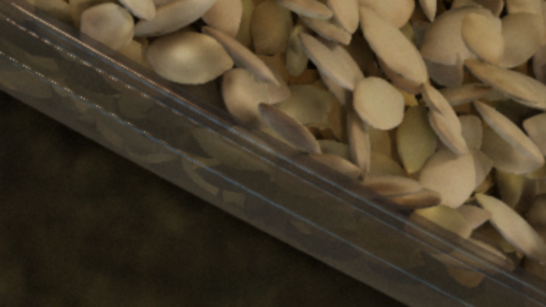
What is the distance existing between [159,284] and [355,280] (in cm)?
4.4

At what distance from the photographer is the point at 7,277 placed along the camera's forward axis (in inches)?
22.97

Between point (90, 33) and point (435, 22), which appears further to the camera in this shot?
point (435, 22)

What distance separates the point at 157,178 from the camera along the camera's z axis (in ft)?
1.978

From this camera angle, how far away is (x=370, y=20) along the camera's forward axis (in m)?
0.583

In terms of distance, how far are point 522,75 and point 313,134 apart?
51mm

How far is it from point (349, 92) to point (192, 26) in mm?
34

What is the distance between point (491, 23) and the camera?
1.988ft

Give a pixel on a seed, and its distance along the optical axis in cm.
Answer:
[437,33], 60.0 cm

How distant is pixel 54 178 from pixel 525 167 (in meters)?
0.098

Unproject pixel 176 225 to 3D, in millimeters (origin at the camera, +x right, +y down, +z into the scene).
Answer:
(-20, 15, 601)

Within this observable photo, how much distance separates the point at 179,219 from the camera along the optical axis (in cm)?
60.1

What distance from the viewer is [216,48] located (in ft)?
1.826

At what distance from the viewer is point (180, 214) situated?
602mm

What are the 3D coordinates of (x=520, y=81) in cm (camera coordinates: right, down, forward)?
(5.1, -1.5, 60.0)

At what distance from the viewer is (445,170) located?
583 millimetres

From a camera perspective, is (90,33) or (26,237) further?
(26,237)
